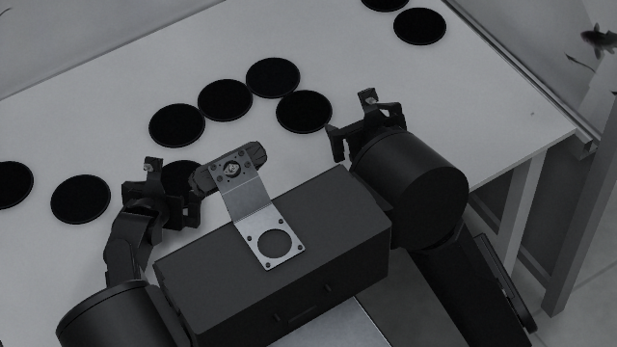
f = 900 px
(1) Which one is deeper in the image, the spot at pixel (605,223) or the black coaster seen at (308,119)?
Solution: spot at pixel (605,223)
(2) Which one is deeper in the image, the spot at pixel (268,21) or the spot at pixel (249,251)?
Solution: spot at pixel (268,21)
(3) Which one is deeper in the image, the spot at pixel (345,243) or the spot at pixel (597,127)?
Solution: spot at pixel (597,127)
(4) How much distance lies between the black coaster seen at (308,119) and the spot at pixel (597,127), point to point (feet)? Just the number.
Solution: 1.9
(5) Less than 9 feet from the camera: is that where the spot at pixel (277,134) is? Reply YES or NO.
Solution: YES
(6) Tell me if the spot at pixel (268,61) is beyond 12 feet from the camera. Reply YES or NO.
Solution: NO
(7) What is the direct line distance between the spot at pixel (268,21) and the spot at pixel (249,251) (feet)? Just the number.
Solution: 3.3
